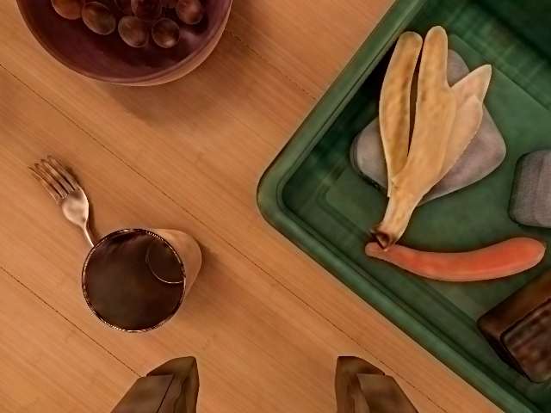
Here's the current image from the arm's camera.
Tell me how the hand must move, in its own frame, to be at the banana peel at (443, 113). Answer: Right: 126 millimetres, up: 62 millimetres and forward: 161 millimetres
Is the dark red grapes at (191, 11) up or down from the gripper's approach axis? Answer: Up
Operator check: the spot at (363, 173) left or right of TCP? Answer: Right
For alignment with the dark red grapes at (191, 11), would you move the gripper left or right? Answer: Left
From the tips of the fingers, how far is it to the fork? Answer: 252 millimetres
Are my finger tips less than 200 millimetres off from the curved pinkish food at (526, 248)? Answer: No
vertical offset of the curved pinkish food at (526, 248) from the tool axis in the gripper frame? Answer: Down: 40 millimetres
